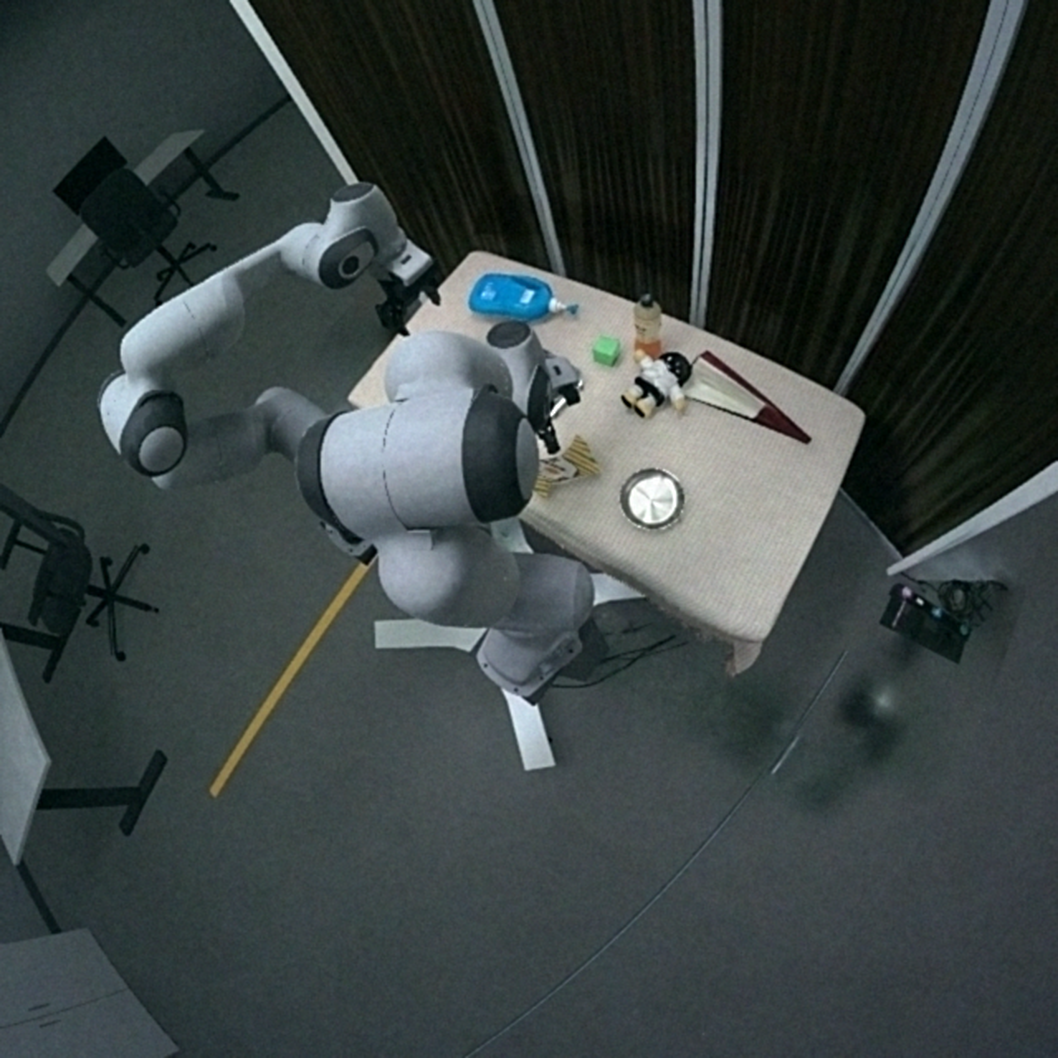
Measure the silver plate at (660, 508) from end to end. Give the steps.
True size ≈ 14.0 cm
Edge pixels: (620, 499), (686, 499)
Size in the image = 686 - 620 = 66 px
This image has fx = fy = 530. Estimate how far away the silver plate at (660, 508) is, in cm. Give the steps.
Depth = focal length × true size / size in the image = 530 × 14.0 / 66 = 112.4 cm
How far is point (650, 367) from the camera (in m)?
1.132
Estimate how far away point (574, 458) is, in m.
1.104
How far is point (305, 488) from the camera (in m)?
0.424
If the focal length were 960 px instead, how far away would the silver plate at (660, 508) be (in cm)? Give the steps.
Depth = focal length × true size / size in the image = 960 × 14.0 / 66 = 203.6 cm
